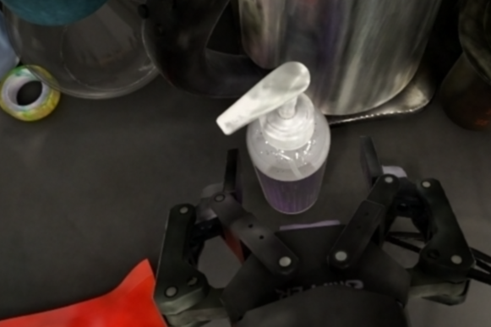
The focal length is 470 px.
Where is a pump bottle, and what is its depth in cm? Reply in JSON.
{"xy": [302, 133], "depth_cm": 22.4}
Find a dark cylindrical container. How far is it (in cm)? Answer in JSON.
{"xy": [486, 87], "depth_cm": 34.0}
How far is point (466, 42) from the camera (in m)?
0.30
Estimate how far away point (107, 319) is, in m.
0.33
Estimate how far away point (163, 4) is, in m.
0.23
